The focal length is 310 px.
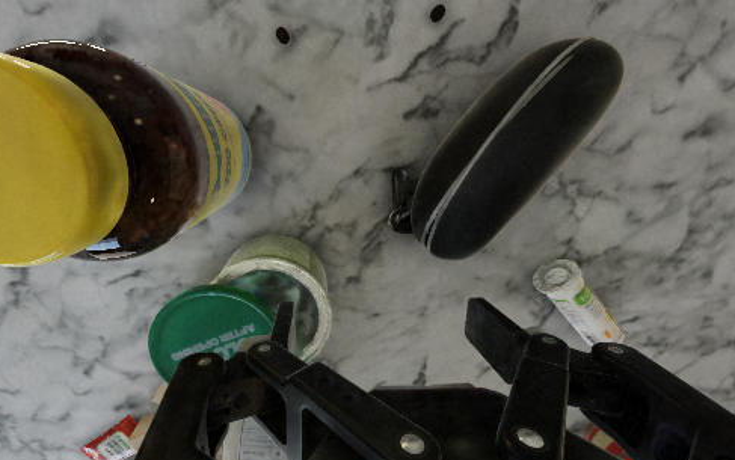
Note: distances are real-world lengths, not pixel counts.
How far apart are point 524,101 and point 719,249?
273mm

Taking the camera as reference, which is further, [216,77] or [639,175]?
[639,175]

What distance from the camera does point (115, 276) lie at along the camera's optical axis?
228 mm

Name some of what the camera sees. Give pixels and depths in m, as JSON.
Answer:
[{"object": "black oval case", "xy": [528, 122], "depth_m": 0.184}, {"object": "red sachet", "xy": [109, 445], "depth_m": 0.257}]

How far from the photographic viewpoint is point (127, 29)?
19.2 cm

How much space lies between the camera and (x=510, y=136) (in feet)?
0.609

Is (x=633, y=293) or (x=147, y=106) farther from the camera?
(x=633, y=293)

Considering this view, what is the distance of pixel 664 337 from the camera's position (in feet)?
1.112

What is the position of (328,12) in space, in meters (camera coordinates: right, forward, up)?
(-0.029, 0.214, 0.145)

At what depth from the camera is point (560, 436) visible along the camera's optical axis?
0.072 m

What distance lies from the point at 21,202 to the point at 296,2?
203 mm

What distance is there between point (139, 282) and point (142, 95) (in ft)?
0.654

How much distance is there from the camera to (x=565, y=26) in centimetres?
24.7

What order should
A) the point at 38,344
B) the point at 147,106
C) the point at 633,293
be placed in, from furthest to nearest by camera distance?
the point at 633,293 → the point at 38,344 → the point at 147,106

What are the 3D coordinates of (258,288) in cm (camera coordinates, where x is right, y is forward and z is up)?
(-7.6, 20.4, -4.1)

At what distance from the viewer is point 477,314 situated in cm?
15.3

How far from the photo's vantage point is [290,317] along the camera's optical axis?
0.128 metres

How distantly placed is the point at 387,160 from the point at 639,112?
195mm
